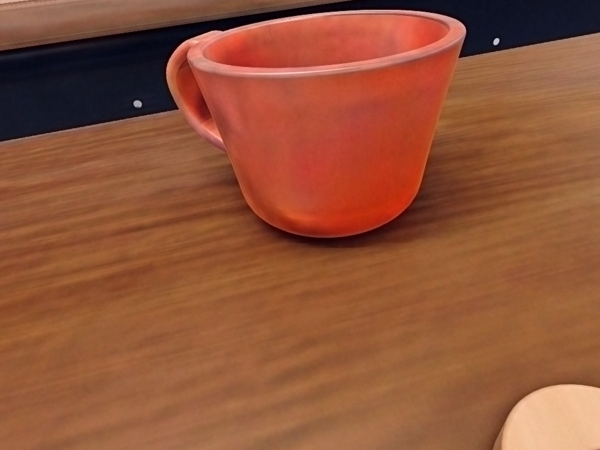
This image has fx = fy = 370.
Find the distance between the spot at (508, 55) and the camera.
The range from the camera to the spot at (508, 55) is 20.2 centimetres.
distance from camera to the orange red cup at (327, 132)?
The distance between the lens and the orange red cup at (327, 132) is 6.6 centimetres.
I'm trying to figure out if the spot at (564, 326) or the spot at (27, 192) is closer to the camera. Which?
Of the two, the spot at (564, 326) and the spot at (27, 192), the one nearest the camera is the spot at (564, 326).
